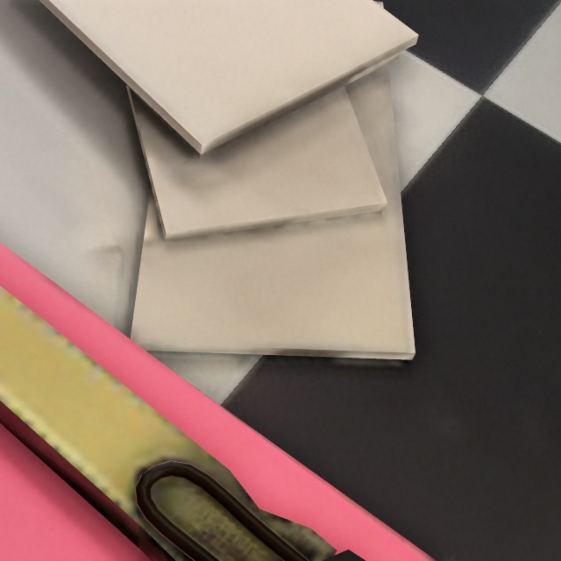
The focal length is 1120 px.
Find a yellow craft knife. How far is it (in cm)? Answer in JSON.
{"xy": [11, 367], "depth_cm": 20.8}
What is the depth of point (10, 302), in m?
0.216
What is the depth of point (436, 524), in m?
0.230
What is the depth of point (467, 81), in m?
0.304
